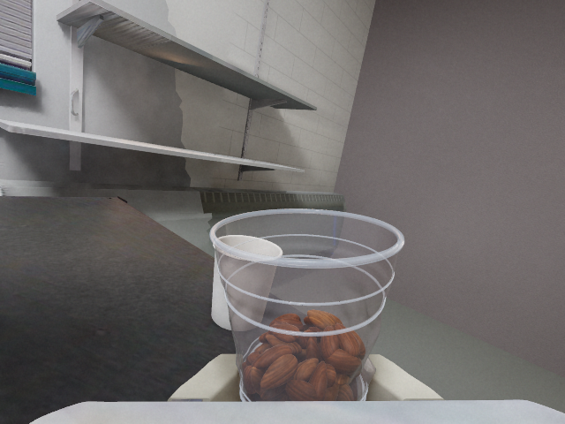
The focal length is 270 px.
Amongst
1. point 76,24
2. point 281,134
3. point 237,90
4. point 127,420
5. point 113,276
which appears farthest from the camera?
point 281,134

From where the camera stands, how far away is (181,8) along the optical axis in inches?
44.34

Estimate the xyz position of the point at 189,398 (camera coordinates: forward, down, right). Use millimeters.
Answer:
(122, 84, -42)

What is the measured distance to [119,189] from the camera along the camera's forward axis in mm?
1027

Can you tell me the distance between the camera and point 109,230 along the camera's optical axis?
21.22 inches

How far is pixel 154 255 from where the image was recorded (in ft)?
1.53

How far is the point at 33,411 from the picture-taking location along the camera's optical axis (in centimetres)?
18.9

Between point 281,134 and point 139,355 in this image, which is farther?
point 281,134

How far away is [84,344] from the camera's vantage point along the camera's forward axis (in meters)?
0.25

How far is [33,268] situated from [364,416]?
1.464 feet

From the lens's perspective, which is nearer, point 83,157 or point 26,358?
point 26,358

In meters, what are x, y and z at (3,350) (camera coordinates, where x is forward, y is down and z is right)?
(0.232, 0.118, -0.237)

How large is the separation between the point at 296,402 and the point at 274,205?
1597 millimetres

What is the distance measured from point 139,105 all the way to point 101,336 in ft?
3.53

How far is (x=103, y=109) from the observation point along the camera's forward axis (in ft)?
3.32

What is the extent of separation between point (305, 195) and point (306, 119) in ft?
1.80

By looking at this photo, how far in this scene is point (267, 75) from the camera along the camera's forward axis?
157.3 centimetres
